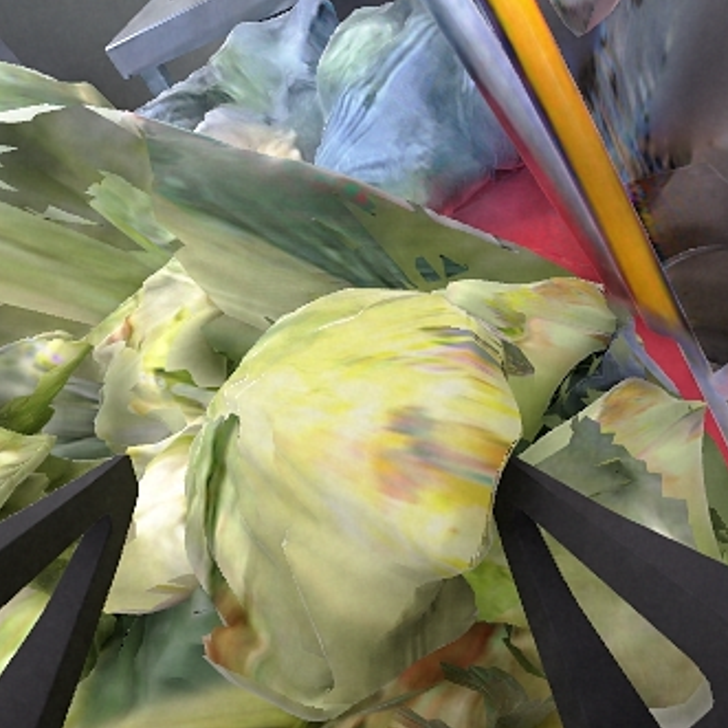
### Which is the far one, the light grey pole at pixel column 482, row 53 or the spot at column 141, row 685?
The light grey pole at pixel column 482, row 53

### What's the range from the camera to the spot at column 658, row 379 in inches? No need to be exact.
About 7 inches

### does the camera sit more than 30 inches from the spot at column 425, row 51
No

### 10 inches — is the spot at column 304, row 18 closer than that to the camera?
No

